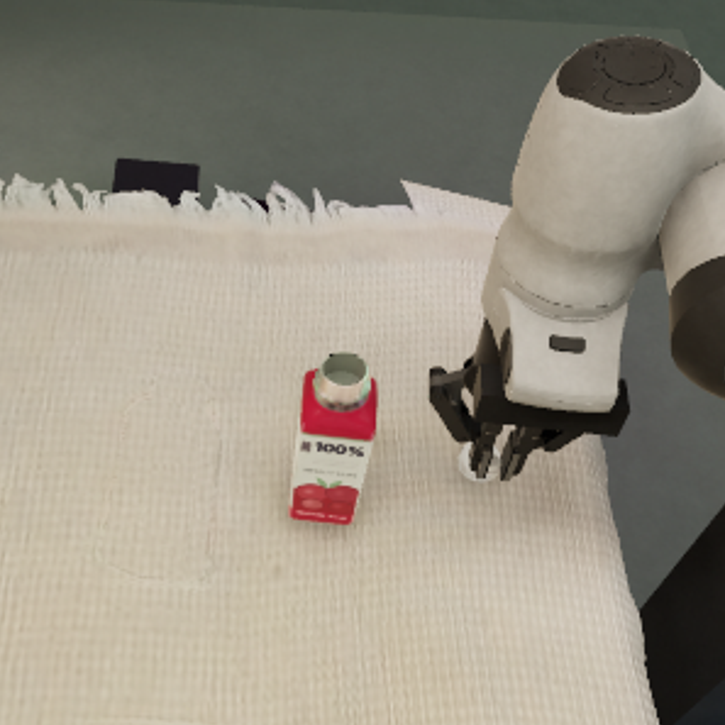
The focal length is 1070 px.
- Which one is less deep in the scene, the point at (245, 213) or the point at (379, 486)?
- the point at (379, 486)
- camera to the point at (228, 211) distance pls
[inches] Say it as you would aloud.
- forty-four inches
- Would you say the point at (445, 277) or the point at (301, 577) is farther from the camera?
- the point at (445, 277)
- Need the farther of the point at (128, 403) and the point at (408, 704) from the camera.
- the point at (128, 403)
- Distance from the point at (245, 213) to the point at (408, 704), in inches? Say it as you would aloud.
- twenty-one inches
- How far is it from the point at (445, 277) over to the point at (379, 486), in inches? Say it as you would aloud.
- ten inches
